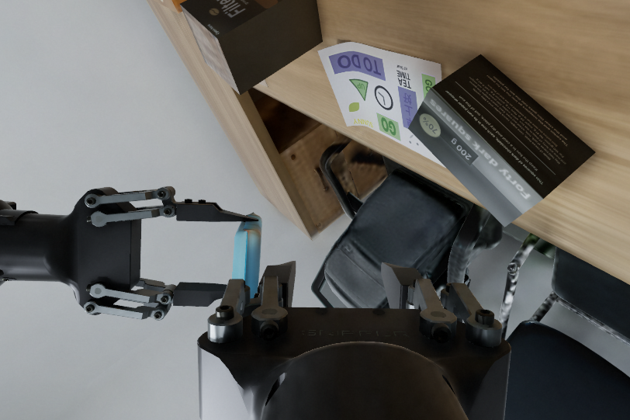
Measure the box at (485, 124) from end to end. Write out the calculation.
Real size ≈ 12.8 cm
Opposite edges: (442, 80), (551, 191)
Size in the image = √((551 − 442)² + (191 − 80)²) = 156 px
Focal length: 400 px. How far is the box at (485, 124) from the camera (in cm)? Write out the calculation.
Distance = focal length × real size / size in the image = 400 × 12.8 / 156 = 32.8 cm
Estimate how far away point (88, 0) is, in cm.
123.5
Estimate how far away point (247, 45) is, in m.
0.499
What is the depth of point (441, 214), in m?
1.166
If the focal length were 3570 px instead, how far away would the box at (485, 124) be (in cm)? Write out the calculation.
Distance = focal length × real size / size in the image = 3570 × 12.8 / 156 = 292.9 cm
